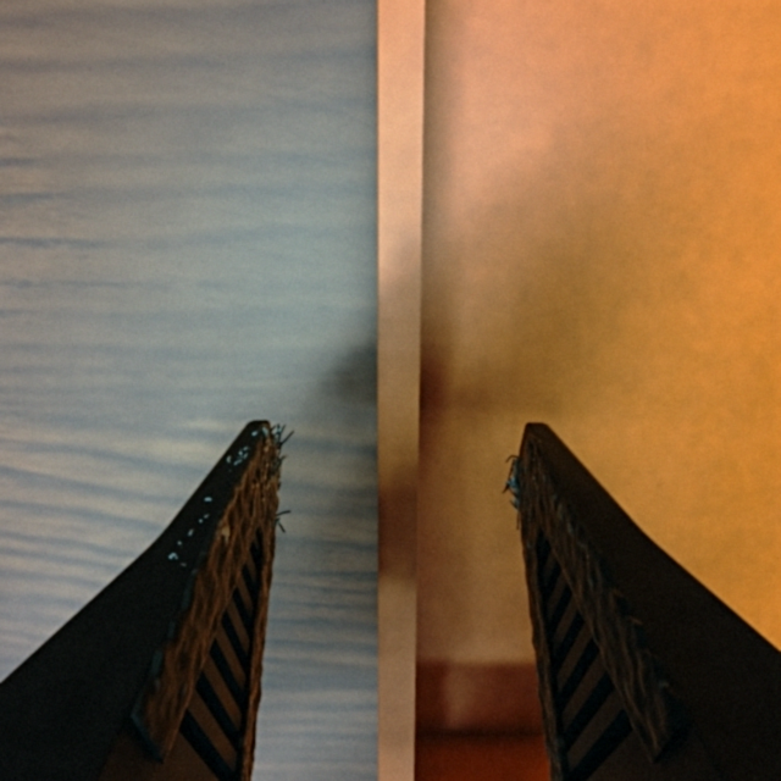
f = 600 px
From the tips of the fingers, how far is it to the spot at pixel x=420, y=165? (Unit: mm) 51
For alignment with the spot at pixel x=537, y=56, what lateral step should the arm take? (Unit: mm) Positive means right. +32
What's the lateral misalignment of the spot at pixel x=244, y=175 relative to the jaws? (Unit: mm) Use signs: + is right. -37
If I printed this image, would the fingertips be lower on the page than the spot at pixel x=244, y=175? yes
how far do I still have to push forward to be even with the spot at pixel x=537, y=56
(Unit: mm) 78
